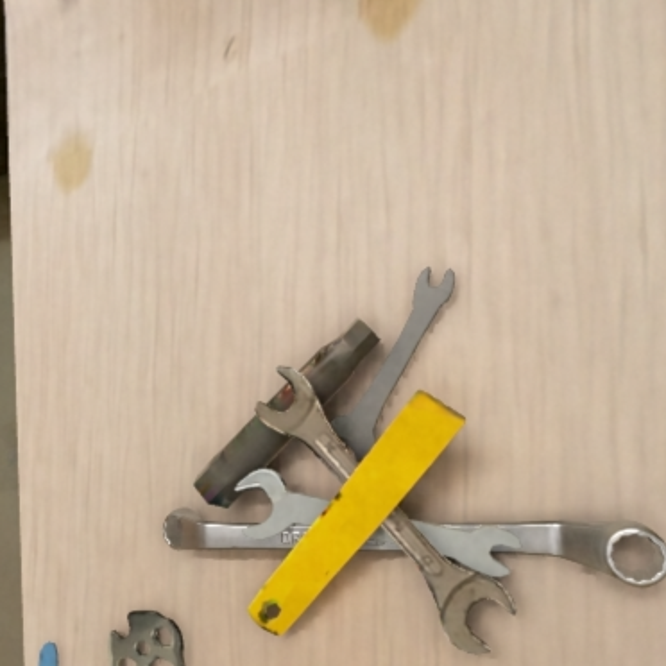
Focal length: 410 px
the grey long tube spanner located at (228, 466) camera range (cm): 20
the rusty open end wrench located at (426, 557) camera range (cm): 16
the silver ring wrench located at (572, 534) camera range (cm): 16
